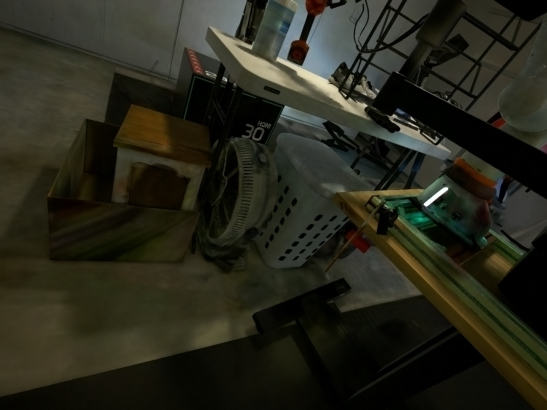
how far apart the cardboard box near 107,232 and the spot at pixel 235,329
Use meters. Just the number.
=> 0.619
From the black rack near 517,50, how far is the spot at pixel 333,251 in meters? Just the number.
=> 1.224
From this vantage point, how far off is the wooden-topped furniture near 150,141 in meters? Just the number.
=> 0.840
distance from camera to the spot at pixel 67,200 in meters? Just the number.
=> 0.820
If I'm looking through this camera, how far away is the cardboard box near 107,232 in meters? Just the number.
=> 0.944
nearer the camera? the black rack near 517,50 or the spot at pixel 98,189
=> black rack near 517,50
